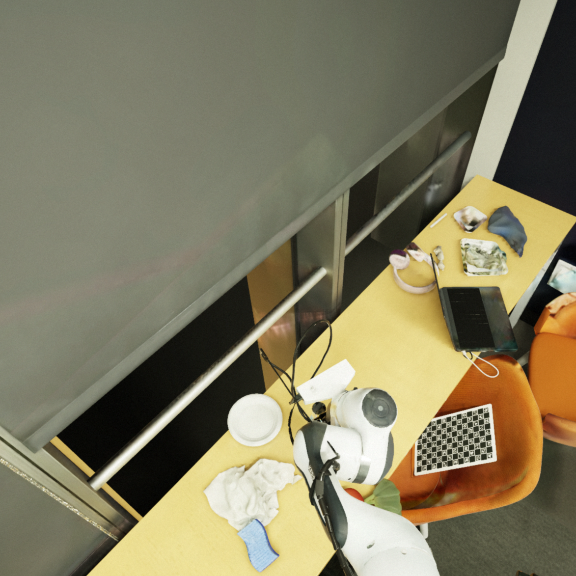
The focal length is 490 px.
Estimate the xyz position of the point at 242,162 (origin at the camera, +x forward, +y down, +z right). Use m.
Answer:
(0.992, -0.252, -0.091)

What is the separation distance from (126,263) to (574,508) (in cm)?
208.6

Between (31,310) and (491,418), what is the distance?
1.39 m

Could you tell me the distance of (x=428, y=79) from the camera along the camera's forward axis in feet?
4.75

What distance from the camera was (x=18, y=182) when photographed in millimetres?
659

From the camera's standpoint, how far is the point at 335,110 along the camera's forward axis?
1154 mm

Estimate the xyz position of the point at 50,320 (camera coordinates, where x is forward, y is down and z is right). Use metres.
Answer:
(0.817, 0.054, -0.395)

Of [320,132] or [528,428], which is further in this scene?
[528,428]

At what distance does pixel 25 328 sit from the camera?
78.6cm

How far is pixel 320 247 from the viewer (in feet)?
5.27

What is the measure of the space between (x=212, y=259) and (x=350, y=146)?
19.84 inches

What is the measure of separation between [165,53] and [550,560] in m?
2.19

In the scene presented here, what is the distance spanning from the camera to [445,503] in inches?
62.73

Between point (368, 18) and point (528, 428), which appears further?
point (528, 428)

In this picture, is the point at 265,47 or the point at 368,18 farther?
the point at 368,18

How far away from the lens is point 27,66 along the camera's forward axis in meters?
0.60

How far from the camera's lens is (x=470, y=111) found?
2.07m
